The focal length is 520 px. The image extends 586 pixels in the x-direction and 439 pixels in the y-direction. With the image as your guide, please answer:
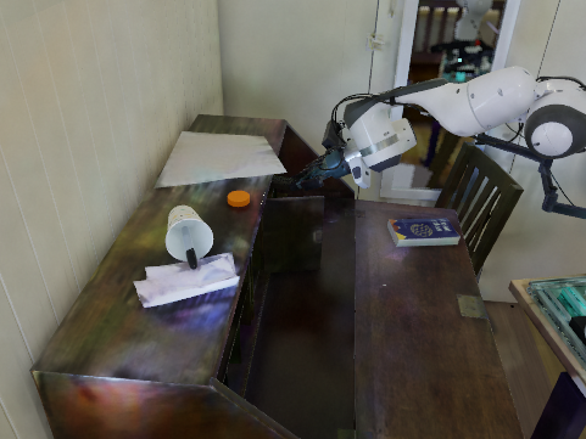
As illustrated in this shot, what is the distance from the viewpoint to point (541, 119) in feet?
3.061

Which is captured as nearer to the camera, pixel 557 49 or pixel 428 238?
pixel 428 238

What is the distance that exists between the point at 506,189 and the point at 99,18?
1.361 m

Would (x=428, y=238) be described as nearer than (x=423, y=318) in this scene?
No

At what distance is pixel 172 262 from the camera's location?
1008 mm

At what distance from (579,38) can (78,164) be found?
1709mm

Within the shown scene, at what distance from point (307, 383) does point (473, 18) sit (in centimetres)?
136.8

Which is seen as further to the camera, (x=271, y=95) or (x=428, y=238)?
(x=271, y=95)

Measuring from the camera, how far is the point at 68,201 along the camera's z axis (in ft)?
2.966

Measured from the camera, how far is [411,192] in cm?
216.5

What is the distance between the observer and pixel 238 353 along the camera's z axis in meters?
1.102

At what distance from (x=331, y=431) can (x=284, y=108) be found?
4.427 ft

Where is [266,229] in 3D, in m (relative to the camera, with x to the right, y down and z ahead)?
(-0.066, 0.024, 1.297)

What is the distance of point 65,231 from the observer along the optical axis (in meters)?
0.899

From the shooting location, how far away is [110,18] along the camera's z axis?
1015mm

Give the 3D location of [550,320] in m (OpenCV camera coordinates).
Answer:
(0.667, 0.262, 1.328)

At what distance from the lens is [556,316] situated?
1.300m
